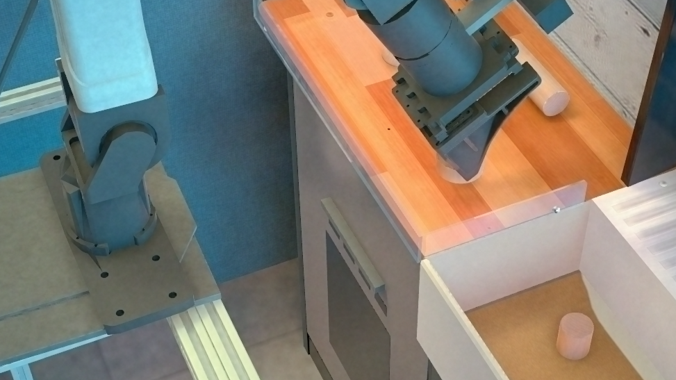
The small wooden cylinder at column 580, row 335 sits 103.1 cm from the camera.
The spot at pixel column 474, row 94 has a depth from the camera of 94.4 cm.
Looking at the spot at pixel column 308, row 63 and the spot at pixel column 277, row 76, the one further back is the spot at pixel column 277, row 76.
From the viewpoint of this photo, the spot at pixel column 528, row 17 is 124.8 cm away.
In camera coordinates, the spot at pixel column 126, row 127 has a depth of 83.6 cm.
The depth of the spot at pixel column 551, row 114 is 113.5 cm.
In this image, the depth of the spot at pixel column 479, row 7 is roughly 93.6 cm.
